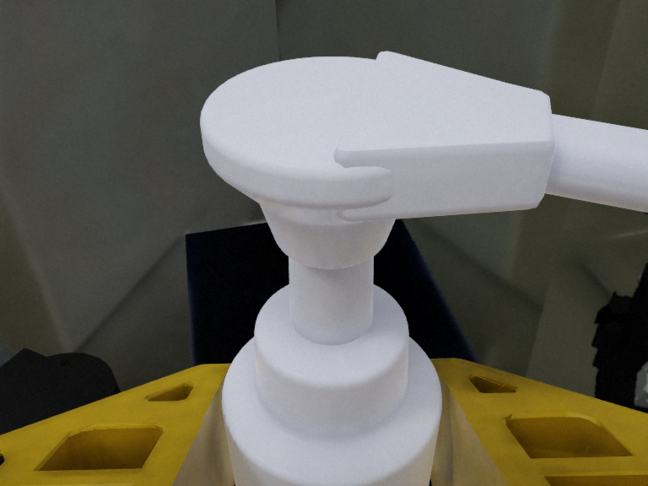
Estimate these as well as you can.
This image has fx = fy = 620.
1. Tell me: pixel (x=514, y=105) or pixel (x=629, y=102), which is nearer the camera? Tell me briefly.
The closer one is pixel (x=514, y=105).
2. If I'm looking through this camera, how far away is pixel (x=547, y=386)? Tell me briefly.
Pixel (x=547, y=386) sits about 81 millimetres away.
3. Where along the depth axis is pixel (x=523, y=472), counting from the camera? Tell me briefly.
Depth: 61 millimetres.
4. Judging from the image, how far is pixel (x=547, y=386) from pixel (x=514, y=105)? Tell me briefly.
~43 millimetres
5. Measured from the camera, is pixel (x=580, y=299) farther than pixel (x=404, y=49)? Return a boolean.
False
